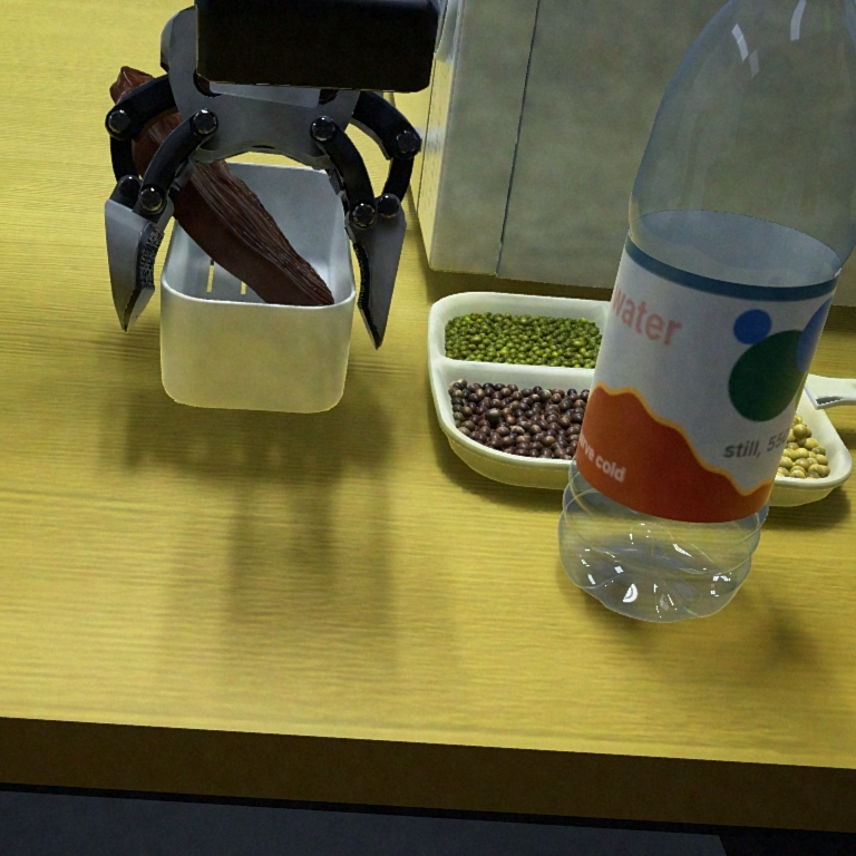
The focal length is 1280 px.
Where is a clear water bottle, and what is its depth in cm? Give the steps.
Location: (638, 501)
Edge pixels: (618, 267), (821, 333)
Span in the image = sqrt((821 - 618)^2 + (333 - 267)^2) = 213 px
True span ≈ 6.1 cm
Depth = focal length * true span / span in the image = 1280 * 6.1 / 213 = 36.7 cm
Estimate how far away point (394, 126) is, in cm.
46.6
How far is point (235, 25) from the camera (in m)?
0.356
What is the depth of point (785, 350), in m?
0.372
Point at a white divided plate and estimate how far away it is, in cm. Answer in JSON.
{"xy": [498, 469], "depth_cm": 48.2}
